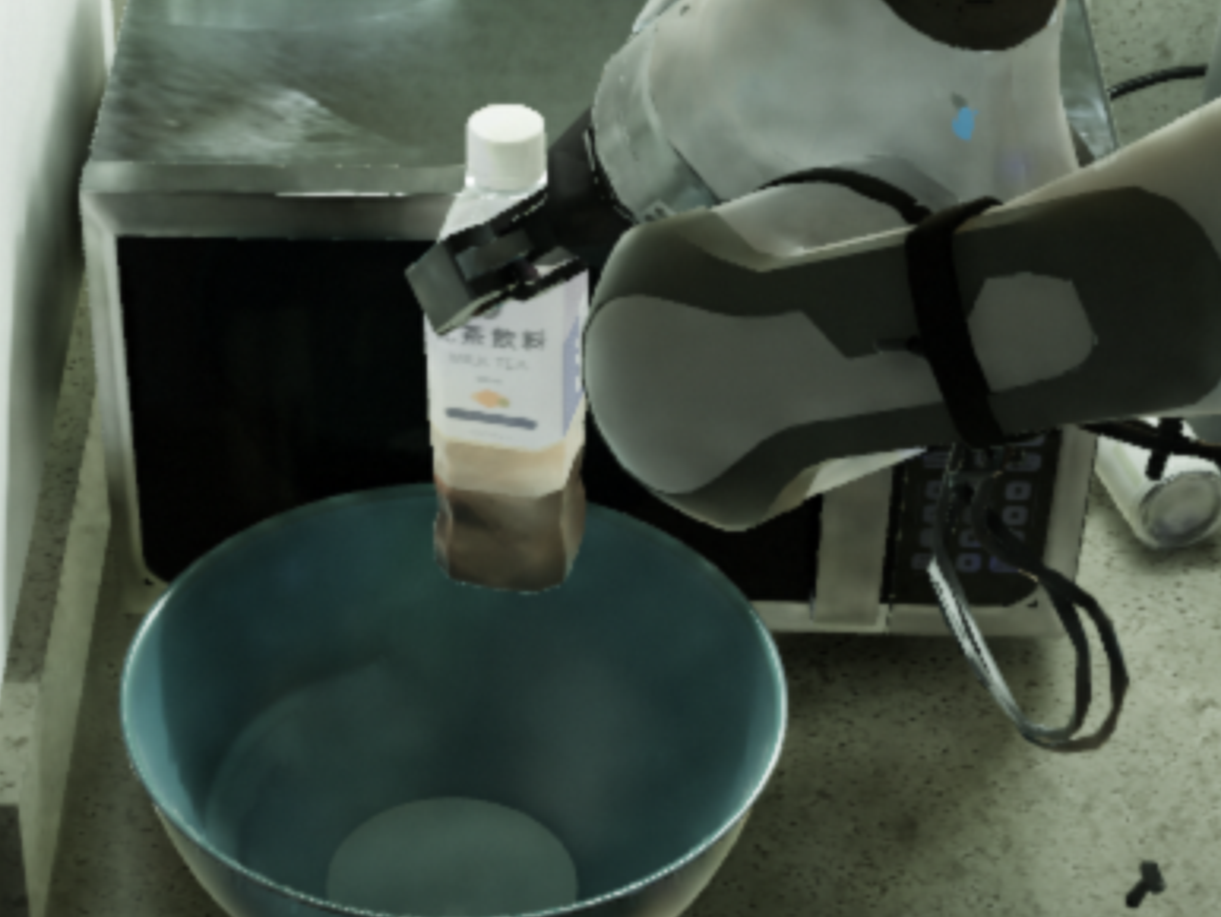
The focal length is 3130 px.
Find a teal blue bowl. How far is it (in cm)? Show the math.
Location: (444, 747)
Edge pixels: (120, 711), (767, 778)
Span in the image = sqrt((767 - 120)^2 + (778 - 711)^2) = 650 px
Physical span: about 29.1 cm
Depth = focal length * physical span / span in the image = 3130 * 29.1 / 650 = 140.1 cm
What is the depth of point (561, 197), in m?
1.148
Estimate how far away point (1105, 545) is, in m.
1.660
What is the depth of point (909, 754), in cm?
153.8
